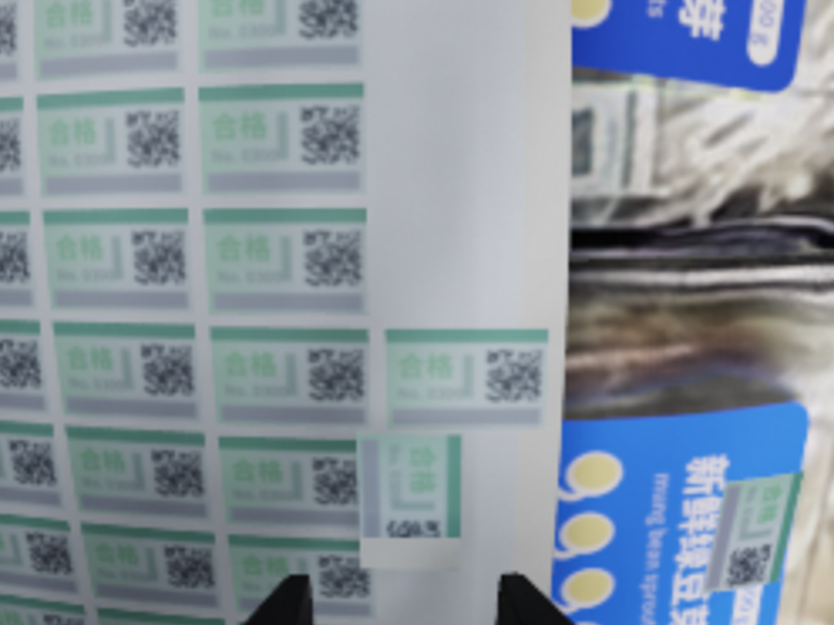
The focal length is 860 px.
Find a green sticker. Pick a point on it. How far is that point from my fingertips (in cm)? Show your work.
Where the fingertips would meet: pixel (405, 609), depth ≈ 10.8 cm
Green sticker: pixel (395, 535), depth ≈ 14.1 cm
Ahead = object depth − fingertip depth = 14.1 − 10.8 = 3.3 cm
Right of the fingertips ≈ -0.2 cm
Down from the fingertips ≈ 0.1 cm
Distance = √(ahead² + right² + down²) = √(3.3² + (-0.2)² + 0.1²) = 3.3 cm
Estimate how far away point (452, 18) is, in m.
0.13
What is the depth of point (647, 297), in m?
0.14
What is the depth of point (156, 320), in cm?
13.8
